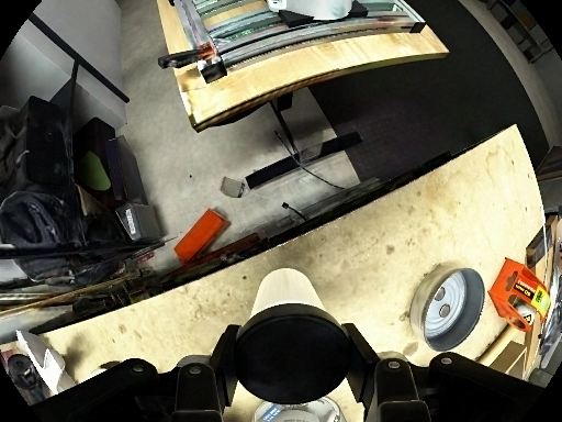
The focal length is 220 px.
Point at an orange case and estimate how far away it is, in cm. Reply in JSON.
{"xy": [191, 246], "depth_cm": 101.6}
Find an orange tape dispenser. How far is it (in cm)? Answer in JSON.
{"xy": [508, 287], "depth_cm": 16.6}
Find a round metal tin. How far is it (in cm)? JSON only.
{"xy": [463, 293], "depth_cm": 17.5}
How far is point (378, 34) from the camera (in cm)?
32.7
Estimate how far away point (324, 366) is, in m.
0.074
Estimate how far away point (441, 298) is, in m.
0.172
